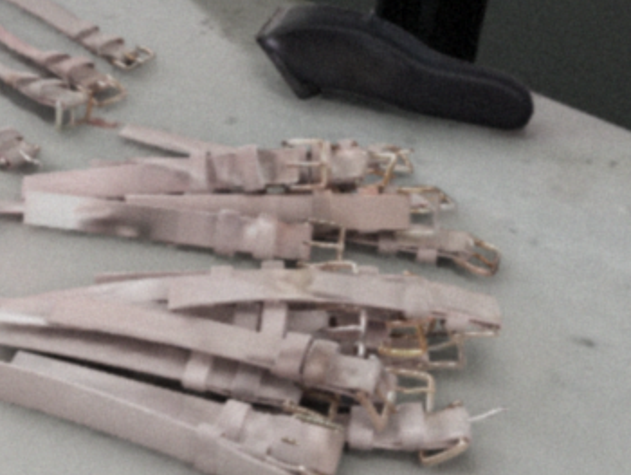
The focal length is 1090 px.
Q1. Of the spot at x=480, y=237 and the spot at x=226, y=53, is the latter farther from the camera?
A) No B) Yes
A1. B

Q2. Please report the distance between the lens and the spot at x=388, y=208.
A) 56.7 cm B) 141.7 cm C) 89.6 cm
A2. A

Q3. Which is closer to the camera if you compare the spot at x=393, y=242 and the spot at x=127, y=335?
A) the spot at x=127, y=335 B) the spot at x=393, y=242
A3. A

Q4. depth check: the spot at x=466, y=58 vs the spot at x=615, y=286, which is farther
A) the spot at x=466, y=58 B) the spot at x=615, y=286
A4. A

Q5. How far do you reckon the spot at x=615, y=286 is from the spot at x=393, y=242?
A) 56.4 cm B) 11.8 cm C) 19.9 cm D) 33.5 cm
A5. B

